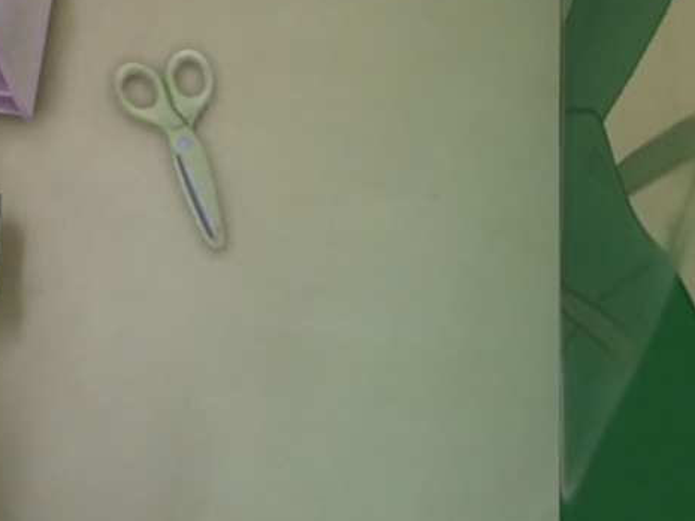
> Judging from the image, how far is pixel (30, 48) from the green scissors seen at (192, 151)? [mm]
114
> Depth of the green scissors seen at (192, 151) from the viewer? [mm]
527
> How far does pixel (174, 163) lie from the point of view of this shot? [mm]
527
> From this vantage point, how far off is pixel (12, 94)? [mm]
485
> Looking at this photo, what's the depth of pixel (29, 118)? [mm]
518
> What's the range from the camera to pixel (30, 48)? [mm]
497
